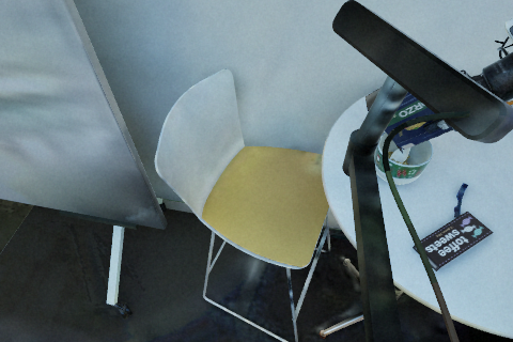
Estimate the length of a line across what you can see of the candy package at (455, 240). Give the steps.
Real span ≈ 6.8 cm
Edges: (445, 224), (464, 253)
Apparent span = √((464 - 445)² + (253 - 224)²) = 35 px
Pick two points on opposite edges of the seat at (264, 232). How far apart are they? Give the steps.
Real span ≈ 94.3 cm
Edges: (207, 77), (296, 318)
Apparent span = √((296 - 207)² + (318 - 77)²) = 257 px
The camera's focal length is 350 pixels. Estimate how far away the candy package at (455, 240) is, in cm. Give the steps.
Distance from the camera = focal length · real span / apparent span = 350 · 6.8 / 35 = 68.0 cm
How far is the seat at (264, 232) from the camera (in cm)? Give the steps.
Distance from the camera = focal length · real span / apparent span = 350 · 94.3 / 257 = 128.4 cm
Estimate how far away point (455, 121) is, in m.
0.252
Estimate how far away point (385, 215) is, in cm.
79.3
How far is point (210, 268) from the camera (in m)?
1.554
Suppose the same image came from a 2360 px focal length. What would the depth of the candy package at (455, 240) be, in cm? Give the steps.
Distance from the camera = focal length · real span / apparent span = 2360 · 6.8 / 35 = 458.5 cm
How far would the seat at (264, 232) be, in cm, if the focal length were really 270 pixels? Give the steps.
Distance from the camera = focal length · real span / apparent span = 270 · 94.3 / 257 = 99.1 cm
